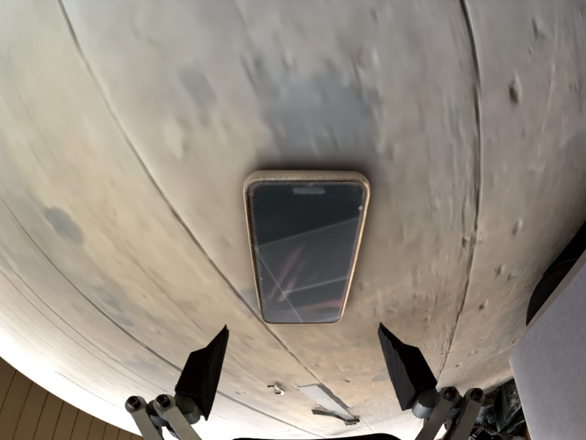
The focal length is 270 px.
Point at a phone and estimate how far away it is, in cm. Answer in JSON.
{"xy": [293, 227], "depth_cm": 17.1}
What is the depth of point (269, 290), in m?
0.209
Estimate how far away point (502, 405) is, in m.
0.539
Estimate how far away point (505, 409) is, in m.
0.517
